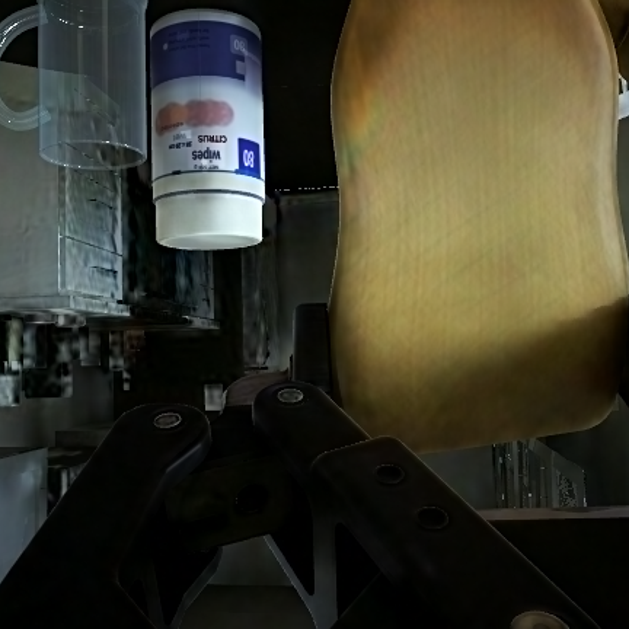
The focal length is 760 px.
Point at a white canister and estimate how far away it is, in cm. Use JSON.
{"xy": [214, 91], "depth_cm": 70.0}
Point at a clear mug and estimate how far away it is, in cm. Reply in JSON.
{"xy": [80, 101], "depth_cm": 60.7}
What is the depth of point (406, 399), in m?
0.156
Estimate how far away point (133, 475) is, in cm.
10.0
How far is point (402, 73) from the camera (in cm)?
14.3
